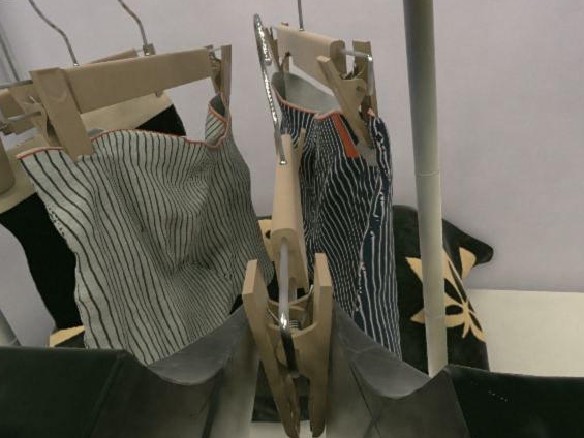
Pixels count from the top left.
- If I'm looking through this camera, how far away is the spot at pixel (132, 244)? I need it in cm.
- approximately 29.0 cm
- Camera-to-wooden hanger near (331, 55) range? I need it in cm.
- approximately 24.6 cm
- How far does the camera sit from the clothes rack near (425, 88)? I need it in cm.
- approximately 32.7 cm
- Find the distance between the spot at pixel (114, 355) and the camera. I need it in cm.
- approximately 3.6 cm
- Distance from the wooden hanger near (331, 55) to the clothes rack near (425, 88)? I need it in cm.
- approximately 11.6 cm
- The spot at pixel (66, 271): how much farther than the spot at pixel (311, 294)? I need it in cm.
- approximately 18.2 cm
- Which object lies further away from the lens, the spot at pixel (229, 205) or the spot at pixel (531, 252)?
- the spot at pixel (531, 252)
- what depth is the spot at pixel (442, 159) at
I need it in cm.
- approximately 64.7 cm
